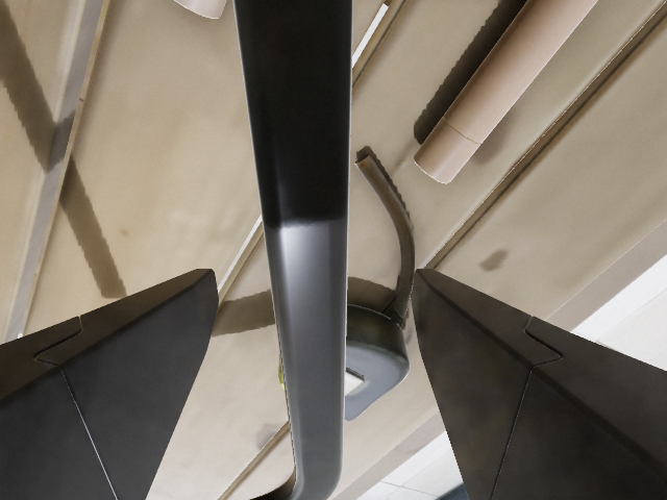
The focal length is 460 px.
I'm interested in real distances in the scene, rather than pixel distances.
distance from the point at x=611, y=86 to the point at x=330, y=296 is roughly 169 mm
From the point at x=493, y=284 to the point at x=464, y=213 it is 58 mm.
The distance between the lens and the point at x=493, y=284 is 273 mm.
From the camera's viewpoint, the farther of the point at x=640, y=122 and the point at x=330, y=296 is the point at x=640, y=122.
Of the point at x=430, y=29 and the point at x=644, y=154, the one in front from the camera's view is the point at x=430, y=29.
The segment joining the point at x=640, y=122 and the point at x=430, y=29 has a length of 112 mm.
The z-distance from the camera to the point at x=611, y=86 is 203 mm.
